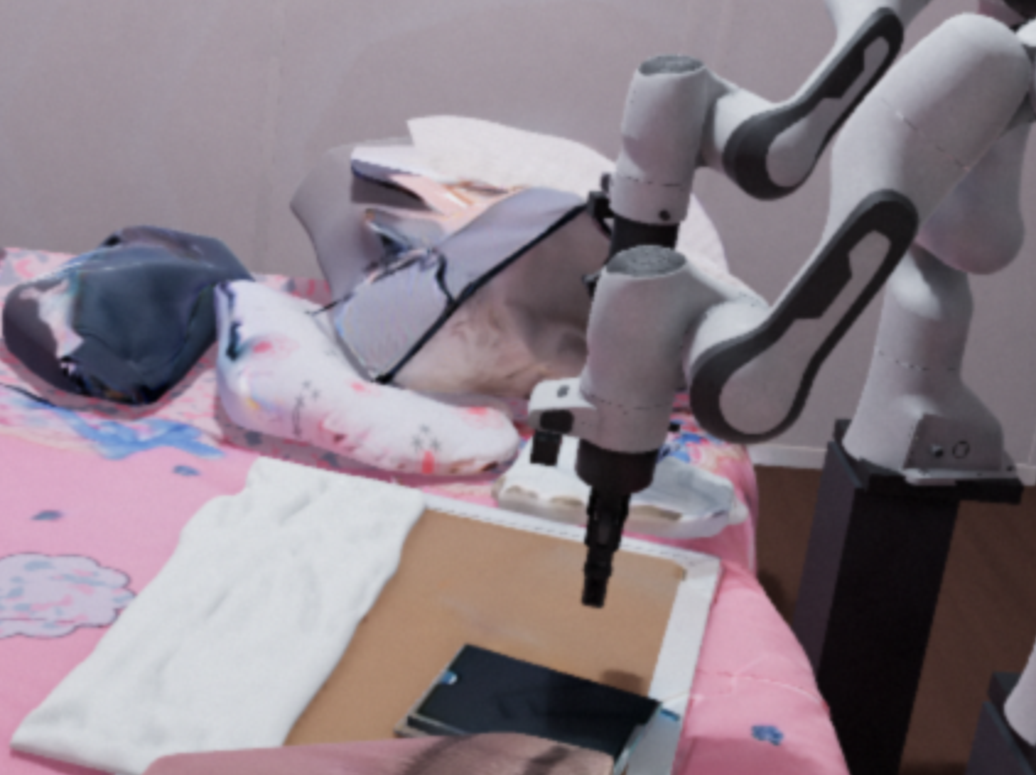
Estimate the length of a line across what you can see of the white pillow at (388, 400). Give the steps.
True size ≈ 39.6 cm
Edge pixels: (218, 344), (520, 445)
Size in the image = √((520 − 218)² + (445 − 344)²) = 318 px
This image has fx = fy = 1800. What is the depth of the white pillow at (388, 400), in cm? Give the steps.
Depth = focal length × true size ÷ size in the image = 1800 × 39.6 ÷ 318 = 224.2 cm
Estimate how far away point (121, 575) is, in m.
1.831
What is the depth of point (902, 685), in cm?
238.8
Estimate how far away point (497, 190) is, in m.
2.304
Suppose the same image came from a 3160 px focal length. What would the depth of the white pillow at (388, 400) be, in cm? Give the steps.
Depth = focal length × true size ÷ size in the image = 3160 × 39.6 ÷ 318 = 393.5 cm
